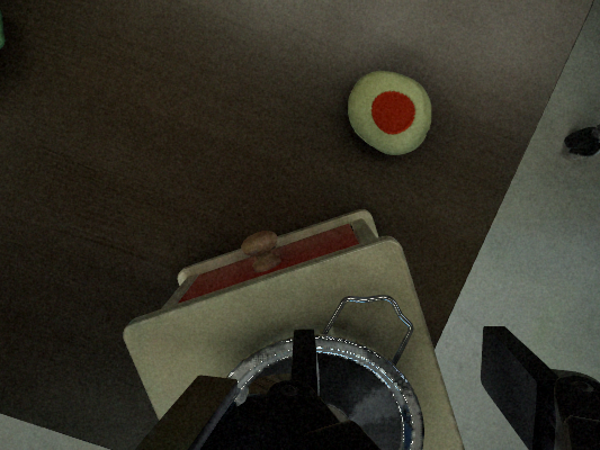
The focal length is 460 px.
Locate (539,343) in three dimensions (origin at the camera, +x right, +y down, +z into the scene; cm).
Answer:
(58.3, 28.9, 111.9)

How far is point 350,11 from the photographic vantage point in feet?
1.007

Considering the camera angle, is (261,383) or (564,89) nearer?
(261,383)

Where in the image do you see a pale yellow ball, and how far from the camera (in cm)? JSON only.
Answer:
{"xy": [390, 100], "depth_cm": 28.3}

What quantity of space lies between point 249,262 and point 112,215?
109 millimetres

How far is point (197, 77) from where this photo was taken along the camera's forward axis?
0.316 meters

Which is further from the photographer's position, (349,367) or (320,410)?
(349,367)

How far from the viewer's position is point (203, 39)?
1.021 ft

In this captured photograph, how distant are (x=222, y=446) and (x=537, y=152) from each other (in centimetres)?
109.5

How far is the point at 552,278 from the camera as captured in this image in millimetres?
1086

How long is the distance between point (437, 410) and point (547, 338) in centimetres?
103.8

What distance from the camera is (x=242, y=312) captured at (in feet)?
0.762

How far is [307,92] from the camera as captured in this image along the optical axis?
317 millimetres

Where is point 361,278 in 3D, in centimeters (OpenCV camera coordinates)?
(3.1, 2.6, 22.8)

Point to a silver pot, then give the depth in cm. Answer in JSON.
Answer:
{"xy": [280, 335], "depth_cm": 22.2}

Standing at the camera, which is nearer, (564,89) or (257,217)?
(257,217)

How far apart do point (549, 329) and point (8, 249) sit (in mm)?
1148

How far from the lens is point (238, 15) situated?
30.8cm

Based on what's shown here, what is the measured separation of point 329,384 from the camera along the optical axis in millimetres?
207
